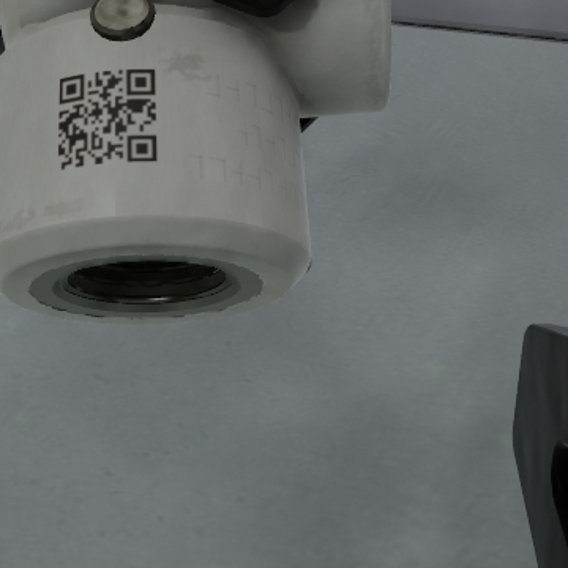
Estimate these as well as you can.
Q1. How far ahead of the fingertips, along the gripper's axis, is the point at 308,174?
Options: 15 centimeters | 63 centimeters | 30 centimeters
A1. 30 centimeters

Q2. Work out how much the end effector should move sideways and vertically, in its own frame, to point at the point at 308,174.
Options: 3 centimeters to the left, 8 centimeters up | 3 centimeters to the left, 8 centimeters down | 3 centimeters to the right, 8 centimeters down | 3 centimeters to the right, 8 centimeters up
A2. 3 centimeters to the right, 8 centimeters down

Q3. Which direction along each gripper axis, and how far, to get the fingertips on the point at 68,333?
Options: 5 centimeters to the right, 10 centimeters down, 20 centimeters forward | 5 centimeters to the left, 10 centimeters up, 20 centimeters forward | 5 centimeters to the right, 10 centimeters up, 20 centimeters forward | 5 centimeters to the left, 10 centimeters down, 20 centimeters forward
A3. 5 centimeters to the left, 10 centimeters down, 20 centimeters forward

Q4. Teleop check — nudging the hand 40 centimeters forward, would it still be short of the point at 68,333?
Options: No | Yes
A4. No

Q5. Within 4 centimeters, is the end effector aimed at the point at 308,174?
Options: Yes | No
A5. No

